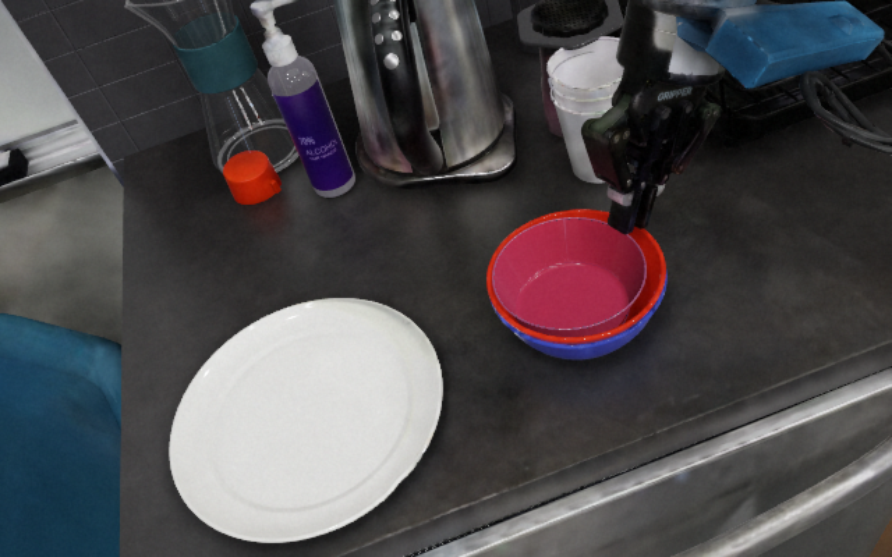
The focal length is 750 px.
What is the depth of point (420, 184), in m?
0.769
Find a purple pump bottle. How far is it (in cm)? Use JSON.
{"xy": [297, 107], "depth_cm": 71.0}
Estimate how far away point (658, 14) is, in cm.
47.9
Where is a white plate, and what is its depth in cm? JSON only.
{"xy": [261, 405], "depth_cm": 62.5}
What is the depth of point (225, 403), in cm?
63.4
